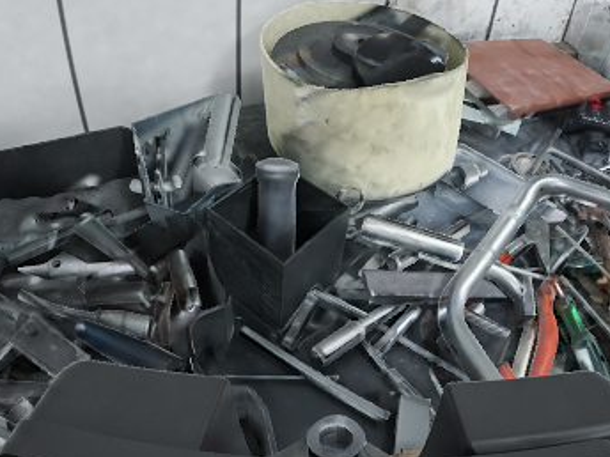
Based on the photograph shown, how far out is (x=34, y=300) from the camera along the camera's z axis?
338 mm

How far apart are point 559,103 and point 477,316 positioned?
34.4 centimetres

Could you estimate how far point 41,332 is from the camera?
0.320 meters

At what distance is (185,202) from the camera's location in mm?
516

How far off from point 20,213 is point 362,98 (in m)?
0.353

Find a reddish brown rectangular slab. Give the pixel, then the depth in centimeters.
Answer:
(541, 78), 61.0 centimeters

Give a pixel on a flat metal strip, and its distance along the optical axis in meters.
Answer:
(258, 342), 0.411 meters

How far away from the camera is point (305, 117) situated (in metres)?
0.439

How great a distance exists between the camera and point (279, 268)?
36.0 centimetres

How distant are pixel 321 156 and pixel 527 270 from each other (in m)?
0.239

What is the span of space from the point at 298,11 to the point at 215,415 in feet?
1.848

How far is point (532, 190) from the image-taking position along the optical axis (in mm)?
453

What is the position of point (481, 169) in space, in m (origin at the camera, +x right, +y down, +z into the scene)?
(0.201, -0.065, 0.536)

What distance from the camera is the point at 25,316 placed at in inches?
13.91

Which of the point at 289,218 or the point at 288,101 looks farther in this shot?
the point at 288,101

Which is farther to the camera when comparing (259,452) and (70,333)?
(70,333)

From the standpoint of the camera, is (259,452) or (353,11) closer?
(259,452)

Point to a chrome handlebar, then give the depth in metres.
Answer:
(470,270), 0.411 metres

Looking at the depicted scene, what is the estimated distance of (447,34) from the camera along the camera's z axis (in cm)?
51.4

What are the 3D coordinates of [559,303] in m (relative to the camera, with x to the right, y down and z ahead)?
(0.235, 0.077, 0.417)
